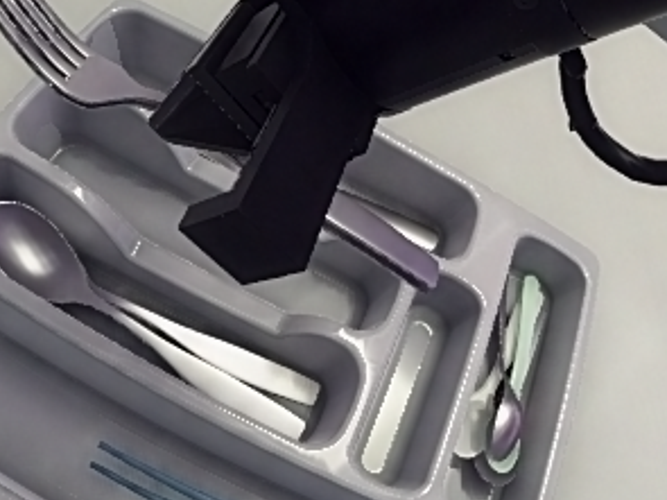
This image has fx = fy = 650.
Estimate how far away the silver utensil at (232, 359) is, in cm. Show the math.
Real size ≈ 12.8 cm
Edges: (99, 298), (316, 398)
Size in pixels = √((316 − 99)² + (398 − 298)²) = 239 px
Distance = focal length × real size / size in pixels = 650 × 12.8 / 239 = 34.8 cm
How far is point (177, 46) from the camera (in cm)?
39.2
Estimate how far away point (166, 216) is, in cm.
37.3
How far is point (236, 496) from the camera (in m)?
0.299
